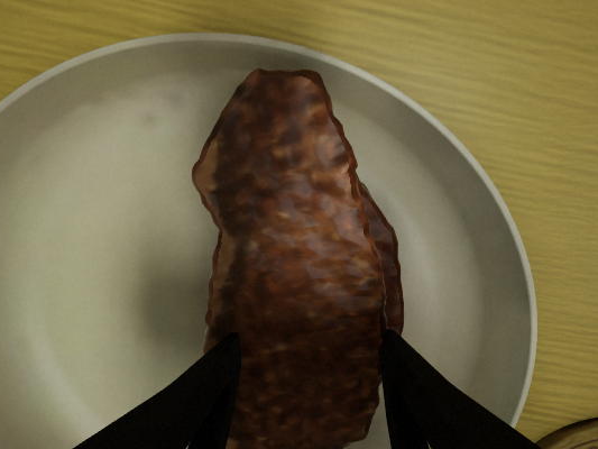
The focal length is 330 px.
Prompt: So how far away from us is the reddish-brown steak at pixel (278, 258) in this picture? Measure in inches. Use a full sentence.
Response: Measured from the camera, the reddish-brown steak at pixel (278, 258) is 4.0 inches away.

Prompt: Which one is closer up, the surface at (95, 428) or the surface at (260, 413)? Use a full sentence.
Response: For the surface at (95, 428) versus the surface at (260, 413), closer to the camera is the surface at (260, 413).

Prompt: What's the distance from my viewpoint to the surface at (210, 86)? Measure in inches. Use a full sentence.
Response: From where the picture was taken, the surface at (210, 86) is about 4.5 inches away.

Prompt: What depth does the camera see the surface at (5, 337) at? Measure in inches. Use a full sentence.
Response: The estimated depth of the surface at (5, 337) from the camera is 5.6 inches.

Prompt: Are the camera and the surface at (329, 229) separated by more than 9.3 inches?
Response: No

Prompt: What distance is the surface at (247, 40) from the camera at? Measure in inches. Use a full sentence.
Response: From the viewpoint of this photo, the surface at (247, 40) is 3.5 inches away.

